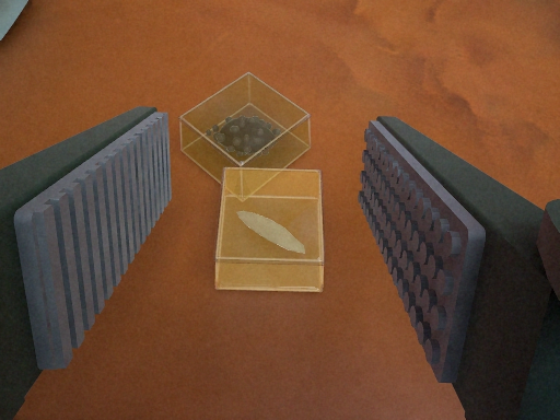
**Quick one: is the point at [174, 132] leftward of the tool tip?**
yes

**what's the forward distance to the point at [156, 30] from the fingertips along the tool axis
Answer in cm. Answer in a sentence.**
Along where the gripper points, the separation between its tips and the point at [156, 30] is 9.0 cm.

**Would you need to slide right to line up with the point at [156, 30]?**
no

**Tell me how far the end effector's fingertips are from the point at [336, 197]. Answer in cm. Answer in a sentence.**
Right now, the point at [336, 197] is 3.8 cm from the gripper tips.

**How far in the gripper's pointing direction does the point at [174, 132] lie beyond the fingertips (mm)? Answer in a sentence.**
Measured along the approach axis, the fingertips are short of the point at [174, 132] by 45 mm.

